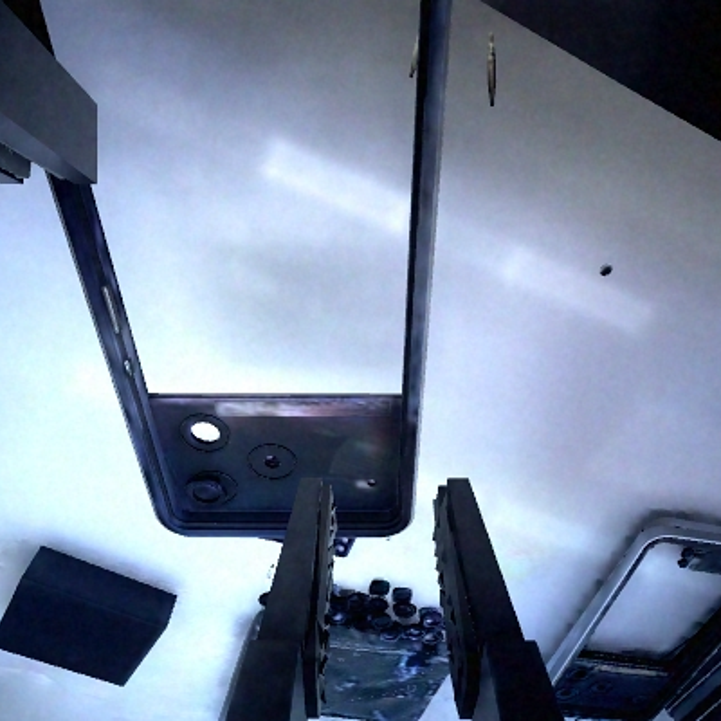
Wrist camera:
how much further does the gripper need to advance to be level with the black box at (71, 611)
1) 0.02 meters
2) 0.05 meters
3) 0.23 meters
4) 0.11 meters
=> 4
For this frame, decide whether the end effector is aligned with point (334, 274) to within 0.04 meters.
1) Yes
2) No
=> 1
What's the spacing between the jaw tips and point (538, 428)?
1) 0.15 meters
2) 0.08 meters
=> 1
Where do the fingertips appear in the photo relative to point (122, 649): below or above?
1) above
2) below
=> 1
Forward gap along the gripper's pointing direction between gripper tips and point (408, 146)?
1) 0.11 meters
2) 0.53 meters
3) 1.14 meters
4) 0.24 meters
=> 1
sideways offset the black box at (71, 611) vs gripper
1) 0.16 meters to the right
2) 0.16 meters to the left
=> 2
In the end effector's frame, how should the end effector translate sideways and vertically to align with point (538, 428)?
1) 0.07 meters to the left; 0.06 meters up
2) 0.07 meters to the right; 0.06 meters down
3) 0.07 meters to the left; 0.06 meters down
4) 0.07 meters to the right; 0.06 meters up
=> 2
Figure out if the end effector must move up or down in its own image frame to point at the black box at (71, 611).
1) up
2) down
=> 2
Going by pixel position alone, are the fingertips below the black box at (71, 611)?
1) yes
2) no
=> 2
